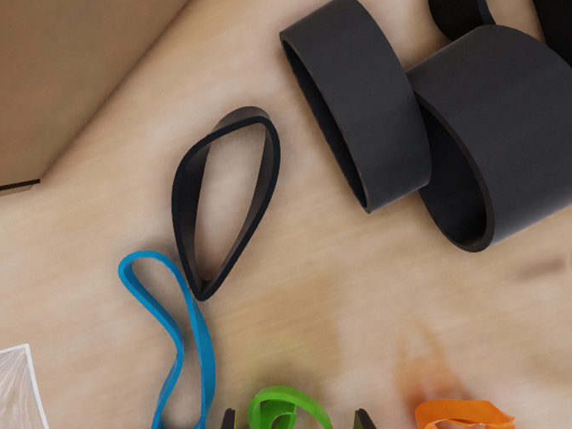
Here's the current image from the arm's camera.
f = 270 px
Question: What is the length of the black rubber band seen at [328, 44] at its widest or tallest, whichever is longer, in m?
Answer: Best guess, 0.048 meters.

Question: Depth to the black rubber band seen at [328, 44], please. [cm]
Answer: I'd say 5.6 centimeters.

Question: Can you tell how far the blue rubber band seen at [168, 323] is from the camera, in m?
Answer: Roughly 0.083 meters.

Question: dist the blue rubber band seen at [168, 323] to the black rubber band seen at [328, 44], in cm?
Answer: Somewhere around 8.7 centimeters.

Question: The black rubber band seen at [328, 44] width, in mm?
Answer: Something like 23 millimeters.

